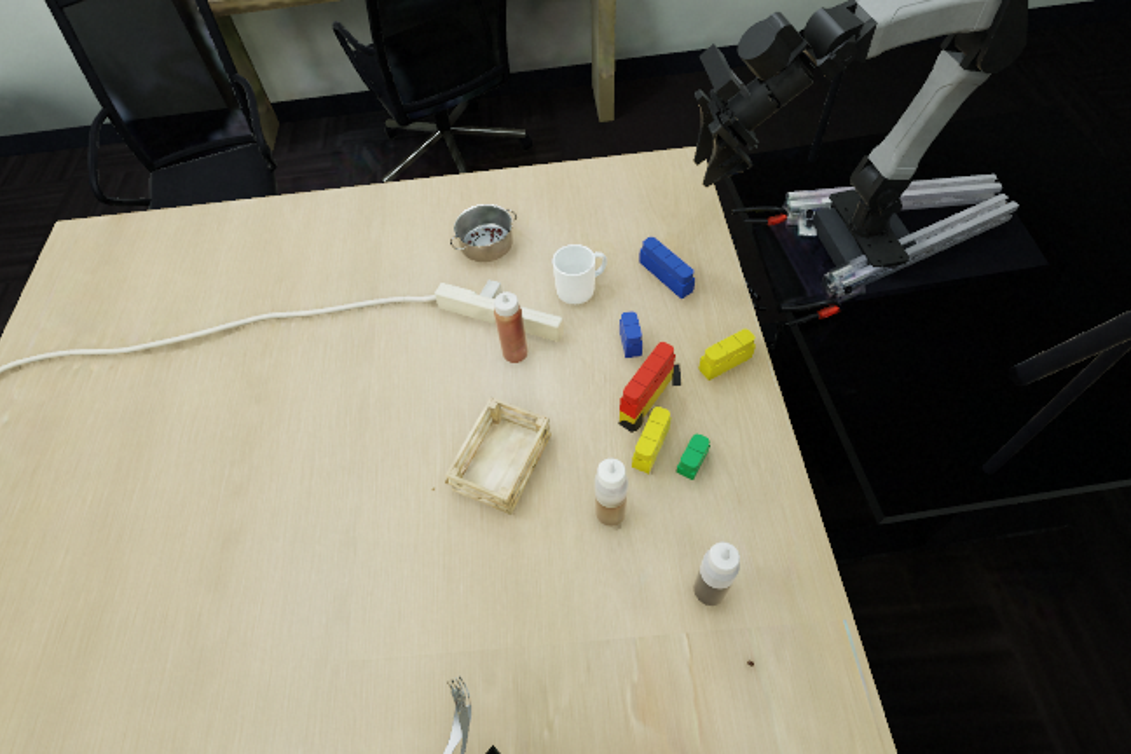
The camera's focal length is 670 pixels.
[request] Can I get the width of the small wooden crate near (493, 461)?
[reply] 12.2cm
